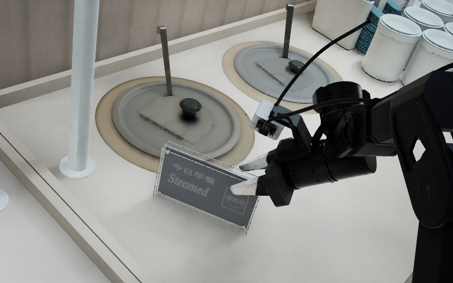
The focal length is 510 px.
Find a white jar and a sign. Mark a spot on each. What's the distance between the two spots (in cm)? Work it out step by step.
White jar: pixel (393, 58), depth ≈ 124.0 cm
Sign: pixel (179, 164), depth ≈ 75.4 cm
Offset in the image plane ≈ 53.5 cm
Depth offset = 124.0 - 75.4 = 48.6 cm
Distance = sqrt(offset in the image plane^2 + depth offset^2) = sqrt(53.5^2 + 48.6^2) = 72.3 cm
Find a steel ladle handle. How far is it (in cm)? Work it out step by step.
Pixel: (164, 49)
Opposite edges: (160, 26), (170, 96)
Apparent size = sqrt((170 - 160)^2 + (96 - 26)^2) = 71 px
Physical size ≈ 13.9 cm
Distance = focal length * physical size / apparent size = 510 * 13.9 / 71 = 99.8 cm
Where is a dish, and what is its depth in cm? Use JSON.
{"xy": [442, 38], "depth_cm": 125.5}
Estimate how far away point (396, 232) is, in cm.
87.2
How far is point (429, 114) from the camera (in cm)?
41.0
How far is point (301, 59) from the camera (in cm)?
127.4
